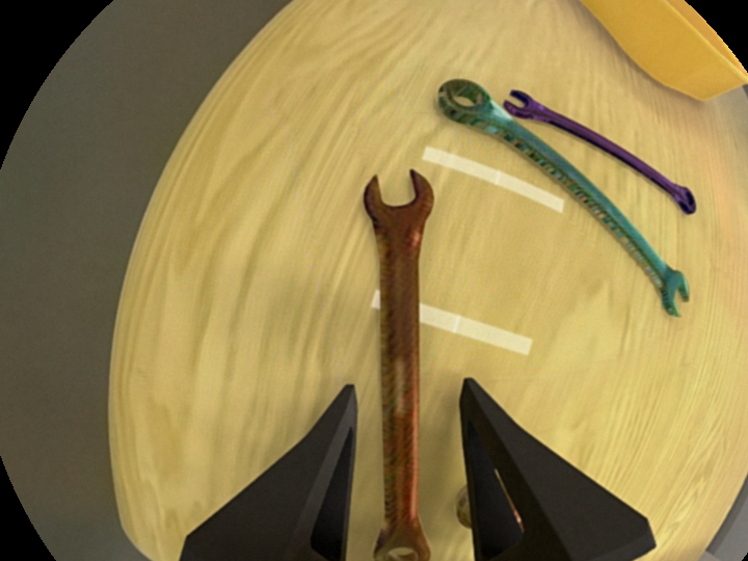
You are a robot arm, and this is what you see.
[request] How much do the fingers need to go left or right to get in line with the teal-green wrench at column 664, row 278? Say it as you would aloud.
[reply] right by fourteen centimetres
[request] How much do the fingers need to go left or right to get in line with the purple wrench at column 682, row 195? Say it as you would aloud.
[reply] right by seventeen centimetres
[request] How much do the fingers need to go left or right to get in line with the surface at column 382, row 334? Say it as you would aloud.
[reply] left by one centimetre
